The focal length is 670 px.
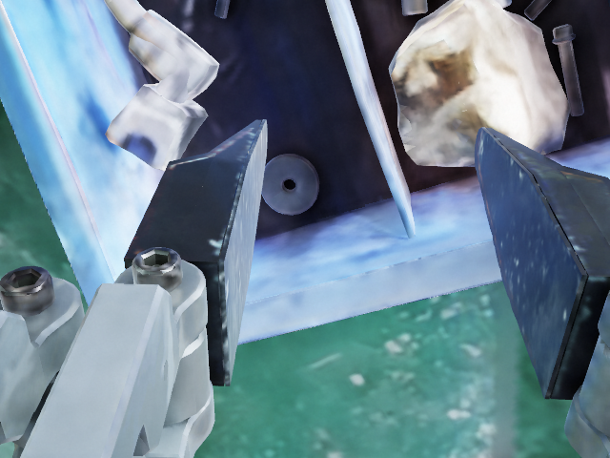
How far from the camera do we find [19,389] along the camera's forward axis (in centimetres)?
6.0

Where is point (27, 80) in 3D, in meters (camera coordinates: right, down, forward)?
(-0.093, -0.050, 0.223)

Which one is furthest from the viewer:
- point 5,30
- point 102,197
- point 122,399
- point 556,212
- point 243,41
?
point 243,41

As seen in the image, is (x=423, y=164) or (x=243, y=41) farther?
(x=243, y=41)

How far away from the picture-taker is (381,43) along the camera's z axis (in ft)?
0.957

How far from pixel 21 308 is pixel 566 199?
71mm

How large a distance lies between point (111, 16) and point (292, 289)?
0.153 metres

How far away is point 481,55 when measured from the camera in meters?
0.238

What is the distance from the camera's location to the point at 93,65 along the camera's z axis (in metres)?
0.266

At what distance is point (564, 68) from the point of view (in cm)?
27.9

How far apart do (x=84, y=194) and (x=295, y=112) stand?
111 mm

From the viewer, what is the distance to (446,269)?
0.221 m

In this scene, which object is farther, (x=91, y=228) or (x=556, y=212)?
(x=91, y=228)

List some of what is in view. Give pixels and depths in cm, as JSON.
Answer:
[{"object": "pale grey connector", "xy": [177, 118], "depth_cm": 21.6}, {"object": "bolt", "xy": [564, 37], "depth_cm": 27.3}, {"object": "grey disc", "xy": [304, 183], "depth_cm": 30.8}]

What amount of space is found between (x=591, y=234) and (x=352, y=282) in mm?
143

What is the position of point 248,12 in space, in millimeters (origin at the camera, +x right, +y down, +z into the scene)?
(-25, -96, 296)

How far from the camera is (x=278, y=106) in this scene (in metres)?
0.305

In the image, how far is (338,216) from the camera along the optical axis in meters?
0.313
